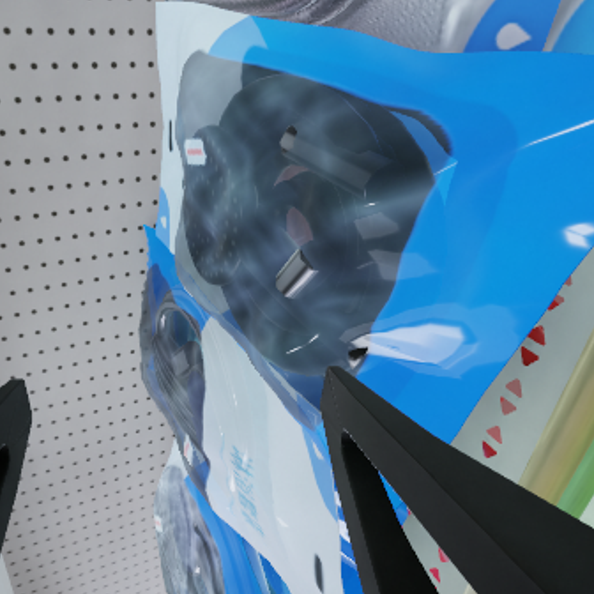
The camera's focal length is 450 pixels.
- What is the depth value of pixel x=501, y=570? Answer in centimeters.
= 6.3
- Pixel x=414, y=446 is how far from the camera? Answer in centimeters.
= 8.2
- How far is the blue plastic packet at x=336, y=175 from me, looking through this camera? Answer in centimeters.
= 13.0
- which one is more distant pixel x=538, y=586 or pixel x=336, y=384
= pixel x=336, y=384
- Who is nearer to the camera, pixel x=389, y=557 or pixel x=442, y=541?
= pixel x=442, y=541
